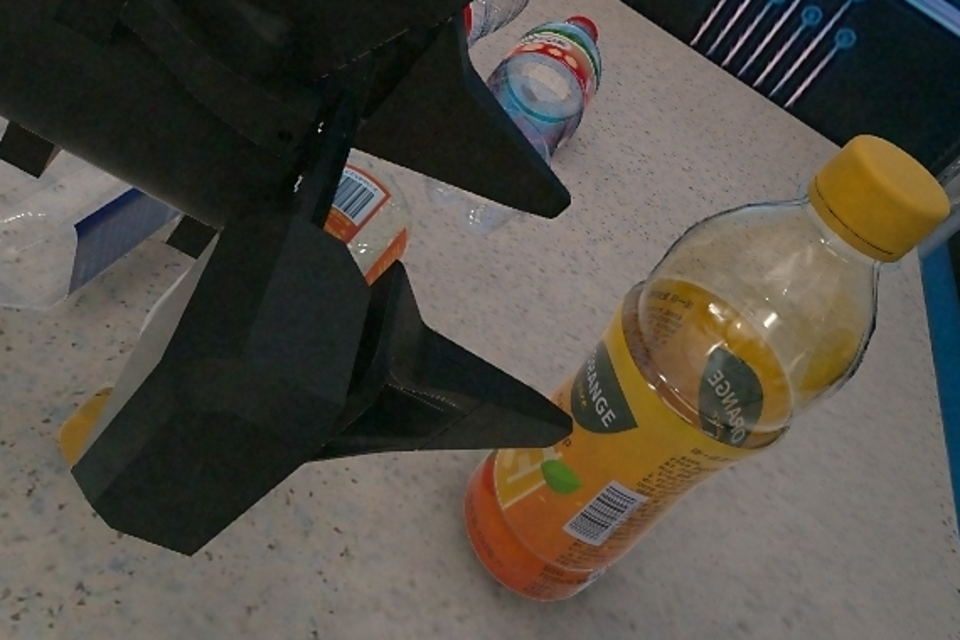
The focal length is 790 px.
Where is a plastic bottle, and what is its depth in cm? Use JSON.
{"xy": [763, 305], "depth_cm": 20.2}
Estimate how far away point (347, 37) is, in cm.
15.4
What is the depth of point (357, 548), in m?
0.283
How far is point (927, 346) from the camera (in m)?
0.573
